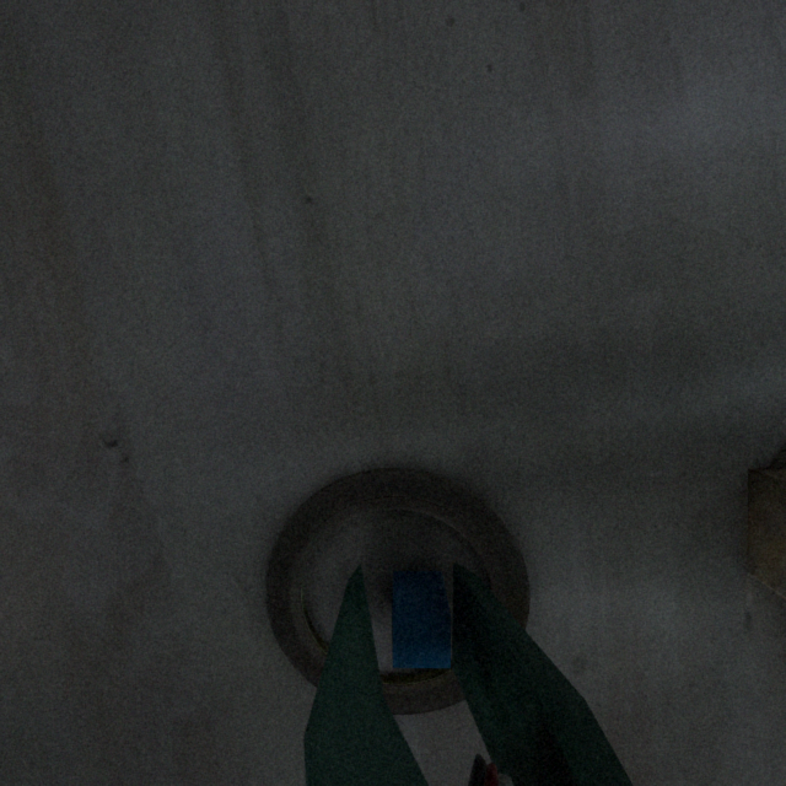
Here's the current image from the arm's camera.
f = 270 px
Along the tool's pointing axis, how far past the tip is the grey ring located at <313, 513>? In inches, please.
0.3 inches
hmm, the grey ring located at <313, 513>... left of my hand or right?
left
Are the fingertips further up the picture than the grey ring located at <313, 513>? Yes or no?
no
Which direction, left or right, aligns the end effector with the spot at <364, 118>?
left
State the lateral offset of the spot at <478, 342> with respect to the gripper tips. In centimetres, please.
2.6 centimetres to the right
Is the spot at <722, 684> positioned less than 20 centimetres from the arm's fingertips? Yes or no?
yes
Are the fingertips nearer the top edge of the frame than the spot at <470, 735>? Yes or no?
yes
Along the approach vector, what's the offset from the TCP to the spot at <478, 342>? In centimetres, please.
0.9 centimetres
